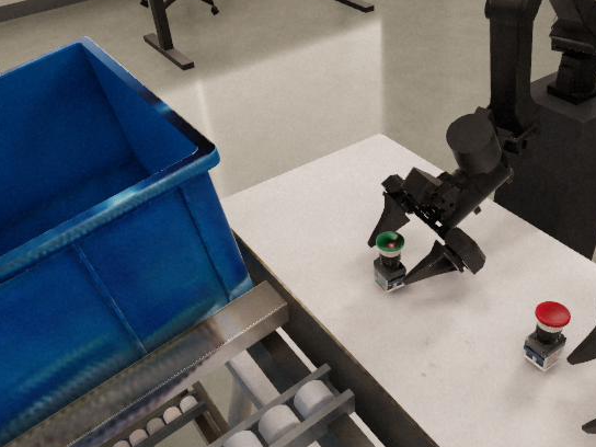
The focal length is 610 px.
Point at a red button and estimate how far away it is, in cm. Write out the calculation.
Position in the image: (547, 331)
Edges: (534, 331), (565, 341)
Apparent size = √((565 − 534)² + (341 − 331)²) = 33 px
Physical size ≈ 4.0 cm
Depth = focal length × physical size / apparent size = 610 × 4.0 / 33 = 73.9 cm
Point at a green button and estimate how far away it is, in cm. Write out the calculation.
Position in the image: (386, 265)
Edges: (373, 262), (400, 262)
Apparent size = 400 − 373 = 27 px
Physical size ≈ 3.9 cm
Depth = focal length × physical size / apparent size = 610 × 3.9 / 27 = 88.1 cm
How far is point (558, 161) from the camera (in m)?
0.97
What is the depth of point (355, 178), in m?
1.09
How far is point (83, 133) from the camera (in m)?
0.80
